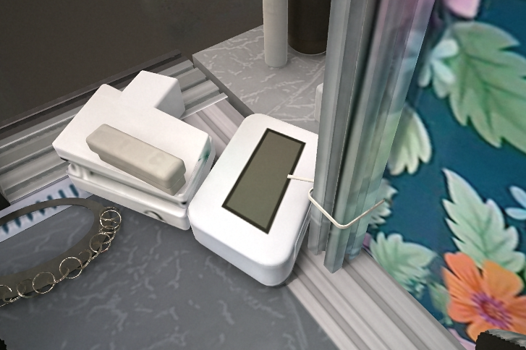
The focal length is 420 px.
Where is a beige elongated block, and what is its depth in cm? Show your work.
Pixel: (170, 171)
Opposite edges: (90, 134), (185, 182)
Span in pixels = √((185 - 90)² + (182 - 134)²) = 106 px
Physical span ≈ 8.9 cm
Distance from the camera = focal length × physical span / span in pixels = 420 × 8.9 / 106 = 35.3 cm
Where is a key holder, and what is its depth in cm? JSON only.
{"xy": [71, 260], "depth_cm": 35.9}
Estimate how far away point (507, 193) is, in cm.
21.6
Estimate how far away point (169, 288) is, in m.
0.345
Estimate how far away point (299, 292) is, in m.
0.344
